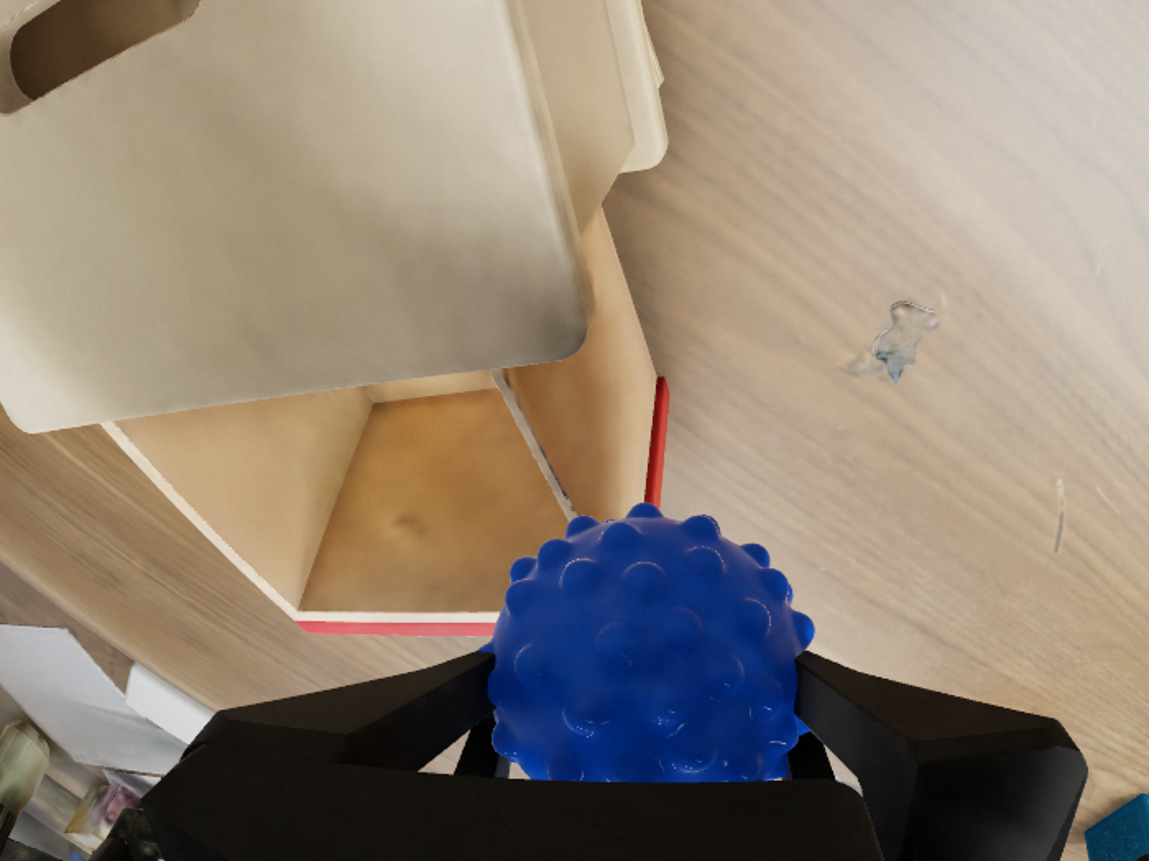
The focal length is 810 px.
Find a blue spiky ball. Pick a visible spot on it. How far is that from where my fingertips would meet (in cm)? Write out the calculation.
Where the fingertips would meet: at (645, 676), depth ~ 14.9 cm
Blue spiky ball: at (659, 689), depth ~ 11.3 cm
Ahead = object depth - fingertip depth = 11.3 - 14.9 = -3.6 cm
Right of the fingertips ~ 0.3 cm
Down from the fingertips ~ -1.0 cm
Total distance = sqrt(ahead**2 + right**2 + down**2) = sqrt((-3.6)**2 + 0.3**2 + (-1.0)**2) = 3.7 cm
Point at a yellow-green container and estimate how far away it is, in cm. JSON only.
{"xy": [4, 776], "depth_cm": 63.8}
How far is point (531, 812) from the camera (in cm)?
6.6
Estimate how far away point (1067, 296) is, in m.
0.232
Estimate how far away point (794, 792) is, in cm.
6.7
